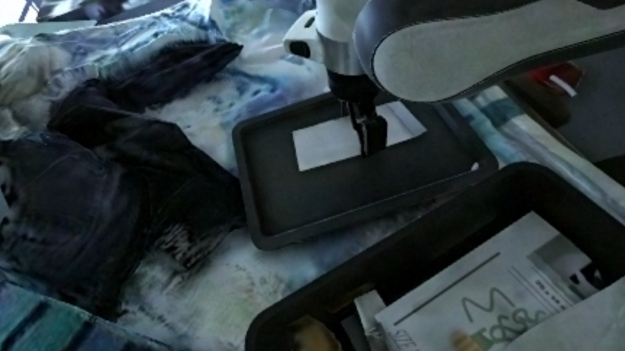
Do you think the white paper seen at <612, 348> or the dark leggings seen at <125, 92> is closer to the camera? The white paper
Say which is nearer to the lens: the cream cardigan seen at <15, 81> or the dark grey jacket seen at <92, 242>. The dark grey jacket
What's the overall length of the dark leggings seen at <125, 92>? 27.9cm
